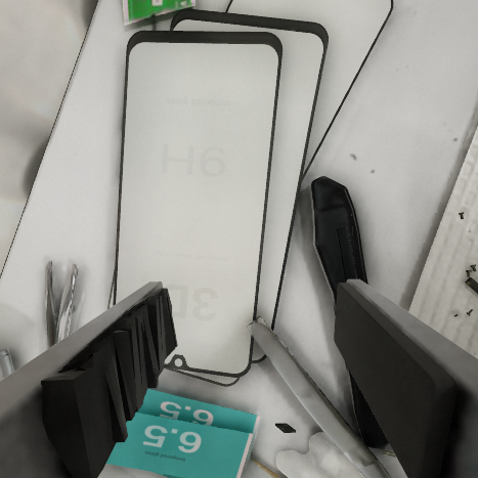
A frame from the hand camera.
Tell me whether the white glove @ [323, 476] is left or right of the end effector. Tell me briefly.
Right for the white glove @ [323, 476].
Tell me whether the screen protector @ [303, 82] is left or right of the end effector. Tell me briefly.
Right for the screen protector @ [303, 82].
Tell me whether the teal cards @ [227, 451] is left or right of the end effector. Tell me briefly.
Left for the teal cards @ [227, 451].
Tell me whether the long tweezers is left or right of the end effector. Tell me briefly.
Right for the long tweezers.
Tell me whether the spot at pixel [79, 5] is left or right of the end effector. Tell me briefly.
Left for the spot at pixel [79, 5].
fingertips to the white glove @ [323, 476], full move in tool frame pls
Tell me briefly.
Shift 3.3 cm right, 9.3 cm down and 2.4 cm forward.
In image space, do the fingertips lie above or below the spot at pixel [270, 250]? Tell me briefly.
In the picture, the fingertips are below the spot at pixel [270, 250].
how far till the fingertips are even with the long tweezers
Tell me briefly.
2.7 cm.
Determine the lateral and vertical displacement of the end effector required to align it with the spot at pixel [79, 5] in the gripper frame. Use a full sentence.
It's 8.5 cm left and 12.3 cm up in the gripper's frame.
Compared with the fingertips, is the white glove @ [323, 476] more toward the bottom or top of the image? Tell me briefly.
The white glove @ [323, 476] is nearer the bottom of the image than the fingertips.
